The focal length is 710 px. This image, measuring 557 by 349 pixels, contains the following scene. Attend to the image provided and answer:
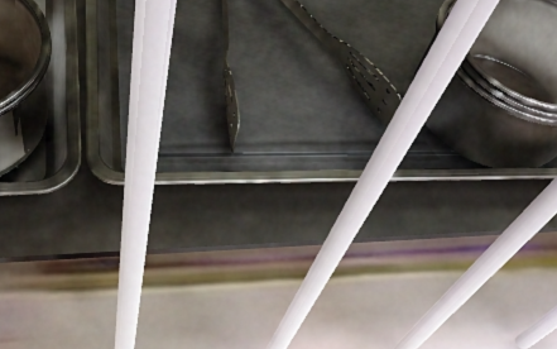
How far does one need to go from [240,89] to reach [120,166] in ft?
0.50

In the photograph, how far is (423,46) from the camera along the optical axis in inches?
31.62

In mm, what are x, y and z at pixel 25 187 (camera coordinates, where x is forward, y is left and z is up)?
(561, 204, -11)

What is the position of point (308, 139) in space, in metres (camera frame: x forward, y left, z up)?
(0.698, -0.029, 0.034)

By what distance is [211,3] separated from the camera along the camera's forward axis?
77.7 centimetres

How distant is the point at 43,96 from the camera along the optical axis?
0.60 metres

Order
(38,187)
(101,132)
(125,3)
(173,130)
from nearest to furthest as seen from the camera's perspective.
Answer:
1. (38,187)
2. (101,132)
3. (173,130)
4. (125,3)

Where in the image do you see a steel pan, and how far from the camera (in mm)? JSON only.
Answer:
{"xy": [538, 32], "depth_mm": 763}

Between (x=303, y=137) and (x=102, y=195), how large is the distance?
7.99 inches

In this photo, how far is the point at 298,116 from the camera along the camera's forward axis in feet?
2.33

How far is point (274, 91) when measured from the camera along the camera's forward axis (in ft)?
2.37

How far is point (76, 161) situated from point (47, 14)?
22.0cm

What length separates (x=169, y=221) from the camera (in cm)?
61.9

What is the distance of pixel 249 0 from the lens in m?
0.79

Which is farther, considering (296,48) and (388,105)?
(296,48)

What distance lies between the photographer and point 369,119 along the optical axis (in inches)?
28.65

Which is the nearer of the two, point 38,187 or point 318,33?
point 38,187
